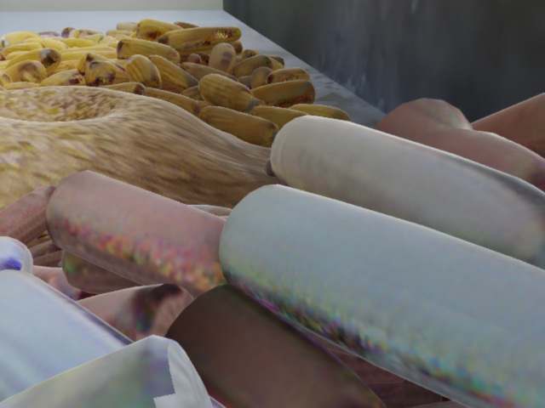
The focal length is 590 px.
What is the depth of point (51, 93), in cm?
93.3
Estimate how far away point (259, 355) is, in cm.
16.6
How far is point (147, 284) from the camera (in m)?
0.231
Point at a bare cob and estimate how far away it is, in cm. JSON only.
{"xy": [494, 305], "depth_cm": 13.2}
